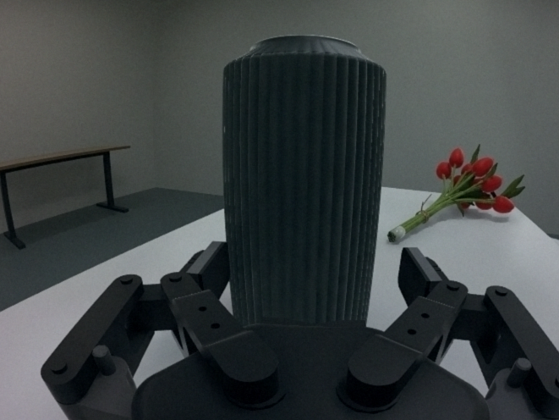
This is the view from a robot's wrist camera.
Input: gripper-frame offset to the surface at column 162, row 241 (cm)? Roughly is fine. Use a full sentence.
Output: It's 21cm to the left, 8cm down and 21cm forward in the gripper's frame.
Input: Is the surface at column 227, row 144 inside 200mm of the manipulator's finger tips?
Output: yes
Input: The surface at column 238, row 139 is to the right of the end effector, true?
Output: no
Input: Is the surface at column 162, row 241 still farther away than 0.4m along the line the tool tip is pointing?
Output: no
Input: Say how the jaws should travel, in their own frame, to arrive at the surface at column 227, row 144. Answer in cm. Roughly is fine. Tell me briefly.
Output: Move 5cm to the left, 6cm up and 2cm forward.
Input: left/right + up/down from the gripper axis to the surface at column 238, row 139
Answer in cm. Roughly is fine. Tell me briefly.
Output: You'd move 4cm to the left and 6cm up.
